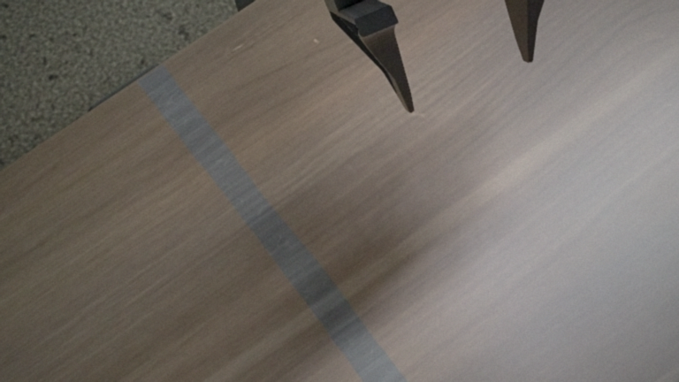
**Tell me the distance from the viewpoint to point (199, 170). Answer in a sentence.**
It's roughly 95.7 centimetres from the lens.

**What's the distance to point (474, 262) from the camera position? Tell me briefly.**
About 91.8 centimetres from the camera.

**what is distance of point (84, 285) to the camera
Tell me briefly.**
Approximately 93.3 centimetres.

**How far is point (499, 18) from me, looking through this camera? Answer in a sentence.**
Point (499, 18) sits about 98.4 centimetres away.

**Give me the range from the camera to point (476, 343). Answer in a sentence.**
It's 89.7 centimetres away.

